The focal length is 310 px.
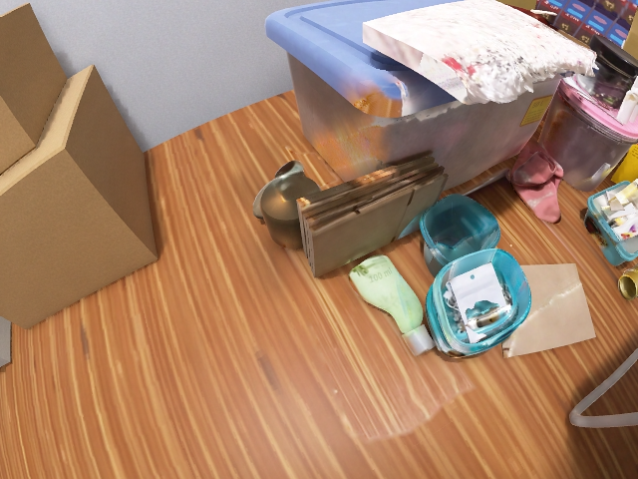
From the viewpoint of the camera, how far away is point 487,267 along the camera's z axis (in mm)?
351

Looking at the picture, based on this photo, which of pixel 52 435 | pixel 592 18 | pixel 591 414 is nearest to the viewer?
pixel 591 414

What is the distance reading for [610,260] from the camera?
0.420m

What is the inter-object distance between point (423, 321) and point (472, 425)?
0.167 metres

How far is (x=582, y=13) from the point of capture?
0.458 metres

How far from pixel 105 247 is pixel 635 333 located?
3.096 feet

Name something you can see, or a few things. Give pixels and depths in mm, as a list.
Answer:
- bucket (568, 144): 472 mm
- folded cardboard (394, 196): 367 mm
- light green bottle (365, 279): 434 mm
- blue tub (516, 279): 340 mm
- foam board (490, 52): 223 mm

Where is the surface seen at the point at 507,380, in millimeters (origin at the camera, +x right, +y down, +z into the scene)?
(267, 199, 359)

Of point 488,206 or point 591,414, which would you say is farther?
point 488,206

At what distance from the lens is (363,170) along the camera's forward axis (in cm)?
46.6

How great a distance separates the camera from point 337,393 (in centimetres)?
38.0

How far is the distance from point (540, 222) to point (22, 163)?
0.857 metres

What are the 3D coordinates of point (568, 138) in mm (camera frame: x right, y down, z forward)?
(496, -201, 465)

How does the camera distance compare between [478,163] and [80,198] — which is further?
[478,163]

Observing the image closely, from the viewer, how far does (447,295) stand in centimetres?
35.8

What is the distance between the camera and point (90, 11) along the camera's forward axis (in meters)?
0.386

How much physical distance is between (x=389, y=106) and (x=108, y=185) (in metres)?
0.410

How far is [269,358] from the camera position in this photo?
41.4cm
